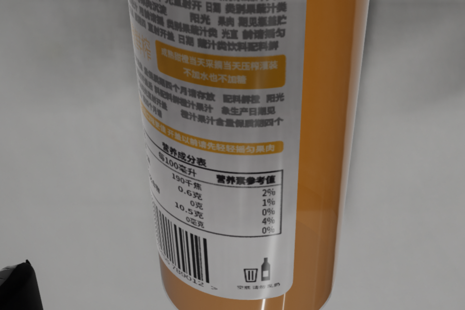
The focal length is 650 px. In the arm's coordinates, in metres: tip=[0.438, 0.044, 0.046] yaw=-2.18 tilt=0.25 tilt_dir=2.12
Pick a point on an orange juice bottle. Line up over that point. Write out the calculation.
Orange juice bottle: at (253, 84)
Going straight down, the gripper lands at: (265, 205)
Error right in the image: about -0.002 m
Error up in the image: about 0.031 m
Image right, in the arm's axes = (cos(yaw), sin(yaw)) = (cos(-2.18), sin(-2.18)) = (-0.572, -0.820)
Image up, in the arm's axes = (-sin(yaw), cos(yaw)) = (0.820, -0.572)
Move = error right * image right + error up * image up = -0.002 * (-0.572, -0.820) + 0.031 * (0.820, -0.572) = (0.027, -0.016) m
Target = tip + move = (0.438, 0.044) + (0.027, -0.016) = (0.465, 0.028) m
Distance to move = sqrt(0.027^2 + (-0.016)^2) = 0.031 m
Already lined up (within 0.02 m)? 0.031 >= 0.02, so no
